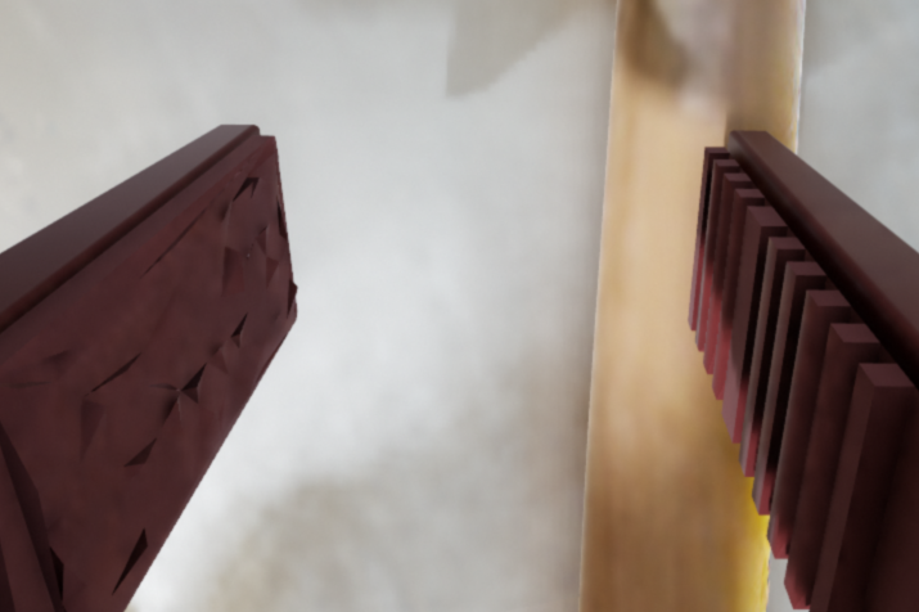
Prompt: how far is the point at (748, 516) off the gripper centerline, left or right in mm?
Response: 33 mm right.

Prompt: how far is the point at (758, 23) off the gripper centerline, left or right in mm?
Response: 34 mm right.

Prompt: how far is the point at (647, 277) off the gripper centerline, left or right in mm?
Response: 19 mm right.

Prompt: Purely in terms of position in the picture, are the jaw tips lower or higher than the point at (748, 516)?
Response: Higher.

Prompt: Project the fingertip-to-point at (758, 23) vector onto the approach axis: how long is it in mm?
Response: About 28 mm.

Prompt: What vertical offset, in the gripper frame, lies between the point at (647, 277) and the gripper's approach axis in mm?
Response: 15 mm down.

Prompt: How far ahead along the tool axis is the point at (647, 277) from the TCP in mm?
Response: About 18 mm.

